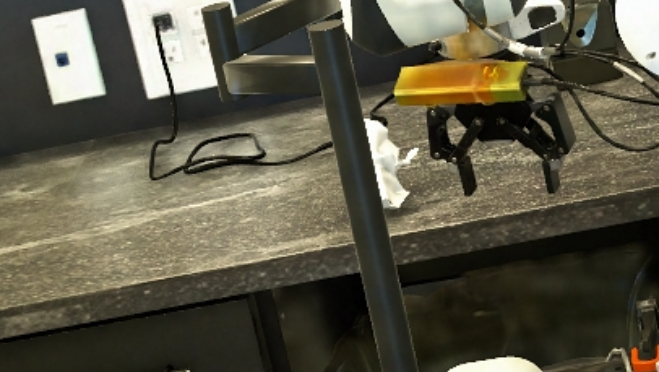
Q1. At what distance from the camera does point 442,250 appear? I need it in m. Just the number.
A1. 3.1

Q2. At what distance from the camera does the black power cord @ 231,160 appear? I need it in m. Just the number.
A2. 3.4

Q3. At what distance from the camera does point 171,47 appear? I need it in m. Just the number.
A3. 3.7

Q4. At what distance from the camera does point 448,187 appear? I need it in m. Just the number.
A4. 3.2

